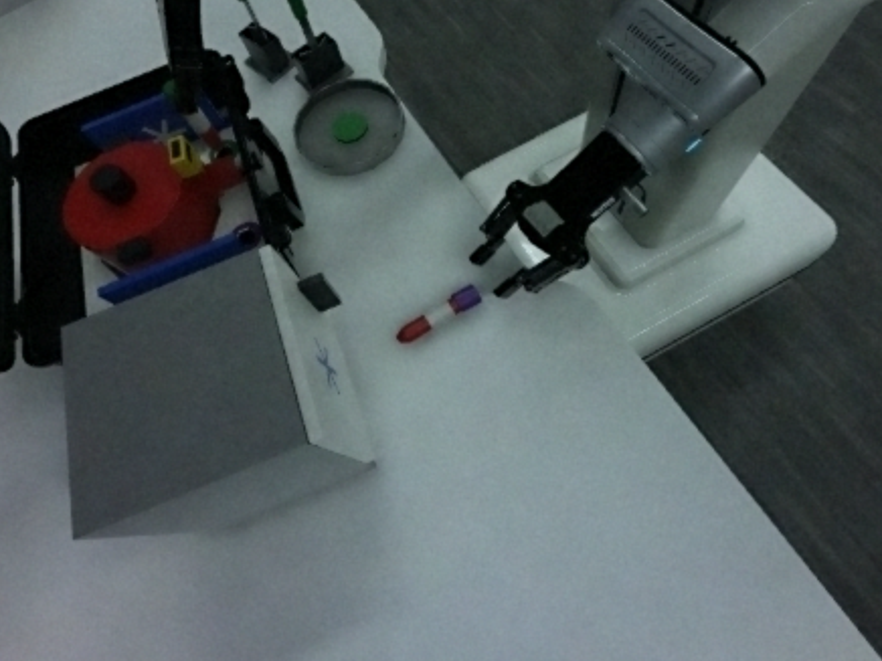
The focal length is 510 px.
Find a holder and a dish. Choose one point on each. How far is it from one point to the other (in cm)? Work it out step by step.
Holder: at (334, 67), depth ≈ 59.7 cm
Dish: at (363, 114), depth ≈ 57.5 cm
Difference in the image plane ≈ 7.2 cm
Depth difference = 59.7 − 57.5 = 2.2 cm
Distance = √(difference in the image plane² + depth difference²) = √(7.2² + 2.2²) = 7.5 cm
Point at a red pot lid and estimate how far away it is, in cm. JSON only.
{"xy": [136, 203], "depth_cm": 44.8}
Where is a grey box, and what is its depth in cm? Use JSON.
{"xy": [241, 389], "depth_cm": 29.1}
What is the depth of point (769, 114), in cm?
63.3
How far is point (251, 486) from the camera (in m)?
0.31
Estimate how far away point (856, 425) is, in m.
1.03
